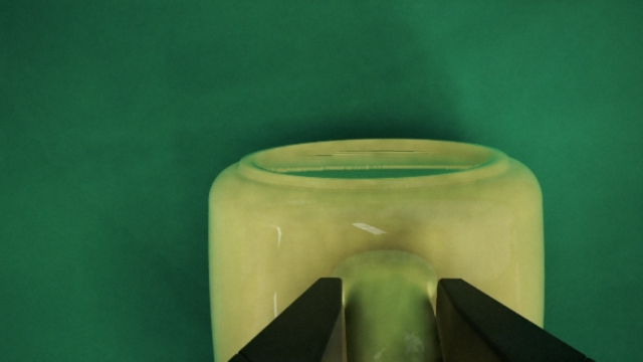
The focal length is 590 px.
What's the additional depth of the point at (121, 22) compared with the point at (470, 220) in m? Digits only.
0.071
Tell me the distance between the camera and the point at (225, 37). Report lengths in m. Digits only.
0.190
Figure out whether the point at (254, 188) or the point at (69, 36) is nearer the camera.
point at (254, 188)
How much farther away does the point at (143, 282) sit than the point at (478, 268) in m? Digits only.
0.094
